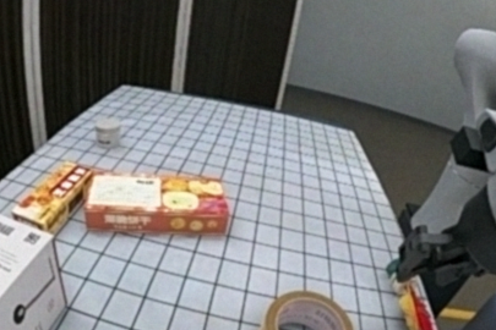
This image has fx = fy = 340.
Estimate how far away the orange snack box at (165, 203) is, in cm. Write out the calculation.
True size ≈ 19.9 cm
Endpoints: (85, 200), (227, 207)
Apparent size = √((227 − 85)² + (207 − 200)²) = 142 px
Distance from the camera = focal length × true size ÷ apparent size = 340 × 19.9 ÷ 142 = 47.6 cm
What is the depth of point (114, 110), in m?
0.830
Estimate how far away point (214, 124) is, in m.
0.826
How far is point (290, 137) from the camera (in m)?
0.821
